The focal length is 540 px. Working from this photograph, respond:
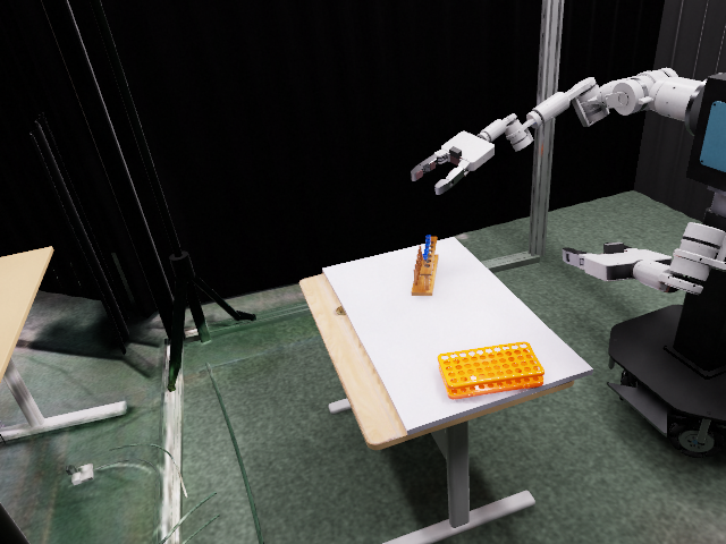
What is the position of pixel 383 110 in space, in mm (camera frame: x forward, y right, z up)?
(2680, 104, 801)

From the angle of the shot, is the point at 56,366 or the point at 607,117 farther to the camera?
the point at 607,117

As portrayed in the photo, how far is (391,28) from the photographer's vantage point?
99.96 inches

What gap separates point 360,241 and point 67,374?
1569mm

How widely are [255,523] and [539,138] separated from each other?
201.1cm

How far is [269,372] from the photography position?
2353 mm

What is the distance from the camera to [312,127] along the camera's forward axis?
8.491 ft

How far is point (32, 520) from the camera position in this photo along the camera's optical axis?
6.018 ft

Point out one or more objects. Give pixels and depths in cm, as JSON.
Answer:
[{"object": "orange plastic test tube rack", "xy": [521, 363], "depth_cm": 135.9}, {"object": "wooden test tube rack", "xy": [420, 279], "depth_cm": 174.3}]

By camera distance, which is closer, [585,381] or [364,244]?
[585,381]

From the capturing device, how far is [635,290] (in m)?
2.565

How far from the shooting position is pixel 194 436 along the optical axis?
207.9cm

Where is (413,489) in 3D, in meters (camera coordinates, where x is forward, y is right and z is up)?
(1.777, 0.166, -0.714)

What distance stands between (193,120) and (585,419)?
2.044 meters

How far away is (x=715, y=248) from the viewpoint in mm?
1013

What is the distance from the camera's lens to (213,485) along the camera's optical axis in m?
1.876

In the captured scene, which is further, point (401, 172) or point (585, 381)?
point (401, 172)

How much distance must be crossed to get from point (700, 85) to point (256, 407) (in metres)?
1.851
